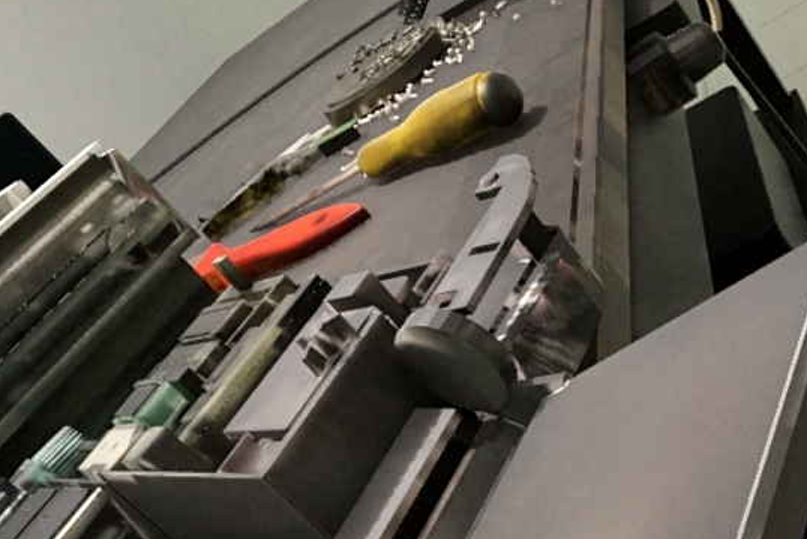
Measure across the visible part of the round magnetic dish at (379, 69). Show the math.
Actual size ≈ 10.2 cm
Edge pixels: (323, 112), (443, 22)
Apparent size = sqrt((443 - 323)^2 + (112 - 22)^2) = 150 px
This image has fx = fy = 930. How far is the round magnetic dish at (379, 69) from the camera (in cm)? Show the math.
Depth = focal length * actual size / apparent size = 930 * 10.2 / 150 = 63.2 cm
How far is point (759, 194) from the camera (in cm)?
111.2
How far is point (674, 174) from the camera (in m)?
0.506
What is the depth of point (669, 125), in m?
0.564
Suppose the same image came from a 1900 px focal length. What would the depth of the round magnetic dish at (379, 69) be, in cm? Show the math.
Depth = focal length * actual size / apparent size = 1900 * 10.2 / 150 = 129.2 cm
